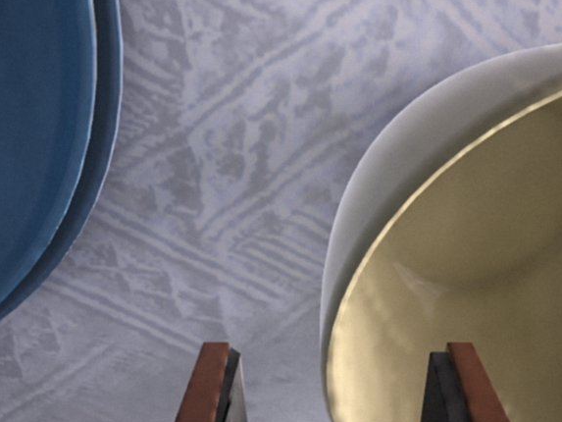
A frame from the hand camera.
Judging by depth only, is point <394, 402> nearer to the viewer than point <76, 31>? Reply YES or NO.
NO
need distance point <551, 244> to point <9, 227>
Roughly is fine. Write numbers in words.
Sixteen centimetres
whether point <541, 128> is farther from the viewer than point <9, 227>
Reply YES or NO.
YES
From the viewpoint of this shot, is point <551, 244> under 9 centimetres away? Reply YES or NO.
NO
